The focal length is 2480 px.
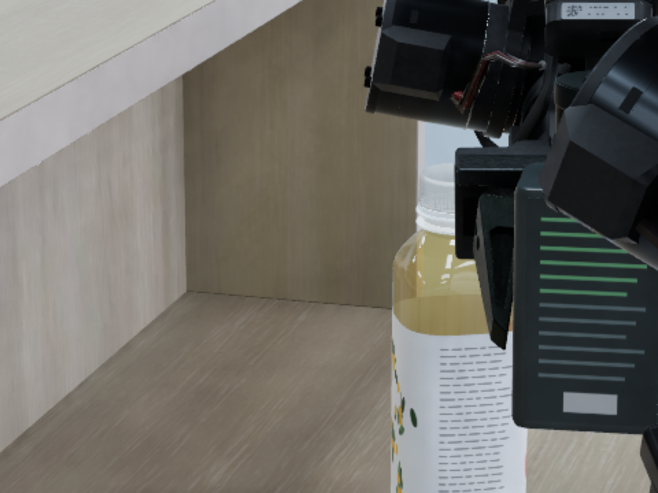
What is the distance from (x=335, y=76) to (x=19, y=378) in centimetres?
30.5

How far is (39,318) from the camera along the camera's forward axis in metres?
1.333

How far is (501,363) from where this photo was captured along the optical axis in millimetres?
1134

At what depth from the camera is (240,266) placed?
5.092 feet

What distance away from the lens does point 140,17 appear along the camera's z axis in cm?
102.6

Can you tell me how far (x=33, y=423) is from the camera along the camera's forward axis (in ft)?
4.389

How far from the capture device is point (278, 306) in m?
1.539

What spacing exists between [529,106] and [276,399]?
1.223ft

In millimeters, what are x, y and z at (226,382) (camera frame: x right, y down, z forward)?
(-58, 77, 1402)

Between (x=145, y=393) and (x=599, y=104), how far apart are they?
0.788 m

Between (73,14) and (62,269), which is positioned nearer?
(73,14)

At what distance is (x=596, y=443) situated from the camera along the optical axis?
1310mm

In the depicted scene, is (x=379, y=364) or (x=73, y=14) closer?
(x=73, y=14)

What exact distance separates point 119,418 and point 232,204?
23.6 cm

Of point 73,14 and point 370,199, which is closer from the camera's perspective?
point 73,14

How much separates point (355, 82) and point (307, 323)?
0.149 meters

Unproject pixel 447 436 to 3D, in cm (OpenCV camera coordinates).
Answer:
(5.4, 8.7, 113.9)

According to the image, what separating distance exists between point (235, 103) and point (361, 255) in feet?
0.398

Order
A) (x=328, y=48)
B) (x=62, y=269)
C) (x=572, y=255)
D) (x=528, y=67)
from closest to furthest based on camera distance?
(x=572, y=255) < (x=528, y=67) < (x=62, y=269) < (x=328, y=48)

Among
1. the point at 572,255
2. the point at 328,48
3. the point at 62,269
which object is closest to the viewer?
the point at 572,255

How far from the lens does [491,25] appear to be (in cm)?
106.3

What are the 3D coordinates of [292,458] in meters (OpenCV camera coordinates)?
(-0.019, 0.110, 1.289)

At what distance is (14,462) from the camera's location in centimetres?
128.3
